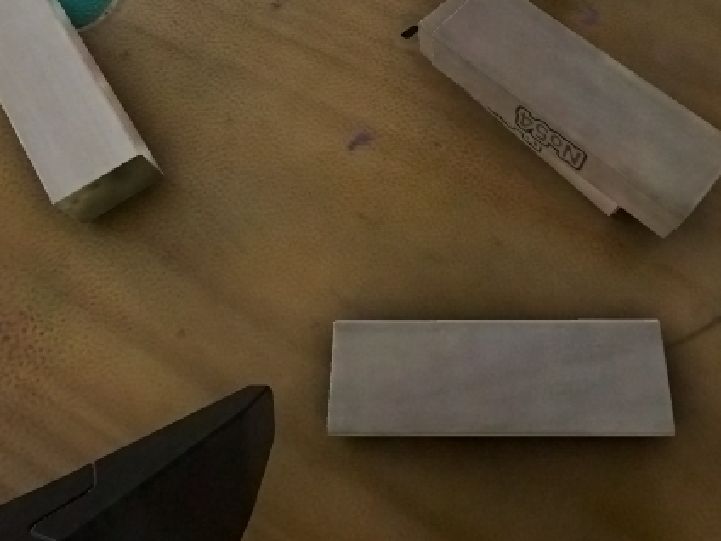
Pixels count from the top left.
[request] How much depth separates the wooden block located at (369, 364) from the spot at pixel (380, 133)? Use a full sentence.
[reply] The spot at pixel (380, 133) sits deeper in the scene than the wooden block located at (369, 364), by 1.2 inches.
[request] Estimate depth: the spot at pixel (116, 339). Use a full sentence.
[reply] Seen from the camera, the spot at pixel (116, 339) lies at a depth of 6.4 inches.
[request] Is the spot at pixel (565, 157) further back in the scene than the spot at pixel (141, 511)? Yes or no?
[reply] Yes
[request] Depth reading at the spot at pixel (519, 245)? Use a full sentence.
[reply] From the viewpoint of this photo, the spot at pixel (519, 245) is 6.0 inches away.
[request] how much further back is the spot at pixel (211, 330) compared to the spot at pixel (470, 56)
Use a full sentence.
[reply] Relative to the camera, the spot at pixel (211, 330) is deeper than the spot at pixel (470, 56) by 0.9 inches.
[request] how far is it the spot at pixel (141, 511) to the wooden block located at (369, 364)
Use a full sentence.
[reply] The straight-line distance between the spot at pixel (141, 511) and the wooden block located at (369, 364) is 2.6 inches.
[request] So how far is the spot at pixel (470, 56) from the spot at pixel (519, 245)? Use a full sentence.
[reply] The direct distance between the spot at pixel (470, 56) and the spot at pixel (519, 245) works out to 2.0 inches.
